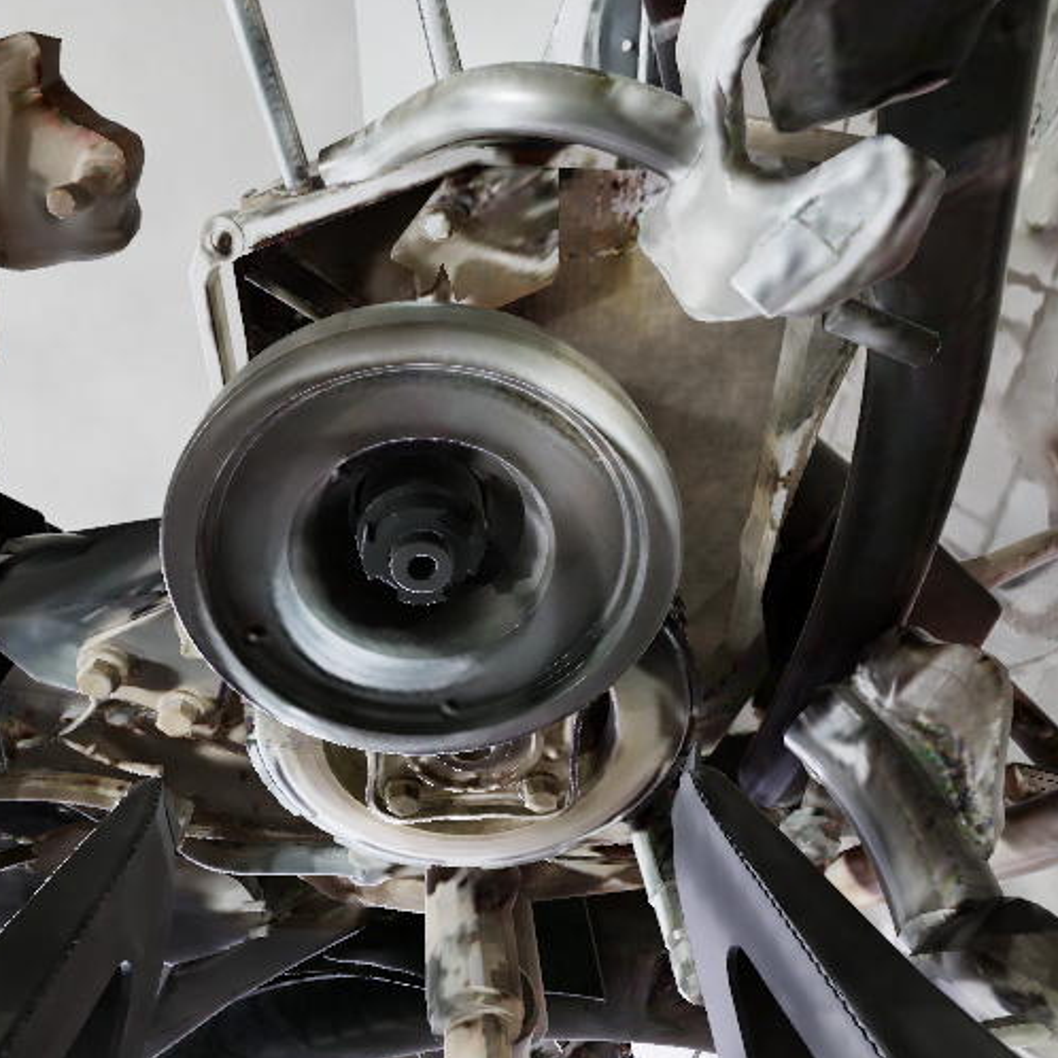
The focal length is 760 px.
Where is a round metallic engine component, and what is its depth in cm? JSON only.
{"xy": [593, 487], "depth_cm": 15.1}
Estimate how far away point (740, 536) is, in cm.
25.6
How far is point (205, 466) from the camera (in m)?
0.141
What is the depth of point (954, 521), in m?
0.571
